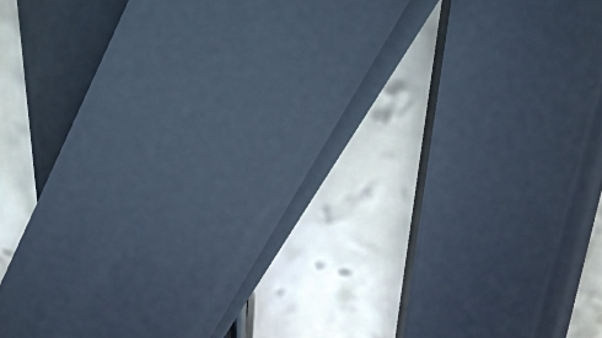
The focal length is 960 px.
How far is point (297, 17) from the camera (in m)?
0.189
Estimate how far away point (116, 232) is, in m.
0.211
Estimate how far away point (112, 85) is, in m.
0.195
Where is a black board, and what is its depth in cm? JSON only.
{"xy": [108, 331], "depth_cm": 22.4}
